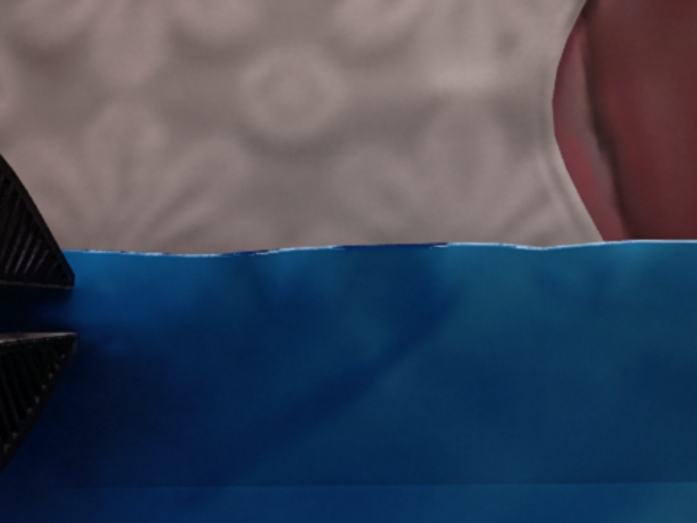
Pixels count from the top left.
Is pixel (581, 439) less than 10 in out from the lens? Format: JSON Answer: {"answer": true}
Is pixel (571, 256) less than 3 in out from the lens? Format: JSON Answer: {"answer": false}
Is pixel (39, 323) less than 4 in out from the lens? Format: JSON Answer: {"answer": false}
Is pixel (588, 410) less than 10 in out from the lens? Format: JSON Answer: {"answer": true}
